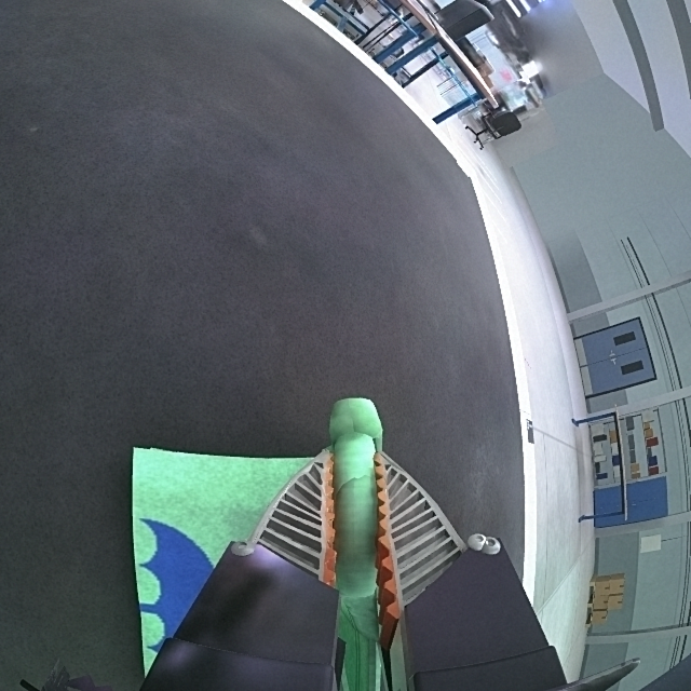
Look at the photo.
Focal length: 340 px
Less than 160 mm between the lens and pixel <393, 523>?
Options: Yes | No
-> Yes
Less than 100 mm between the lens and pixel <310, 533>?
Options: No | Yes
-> Yes
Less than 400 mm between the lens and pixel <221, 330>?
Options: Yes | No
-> Yes
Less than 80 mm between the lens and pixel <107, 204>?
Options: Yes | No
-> No
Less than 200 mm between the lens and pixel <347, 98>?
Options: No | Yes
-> No
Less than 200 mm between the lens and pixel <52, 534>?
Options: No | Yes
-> Yes
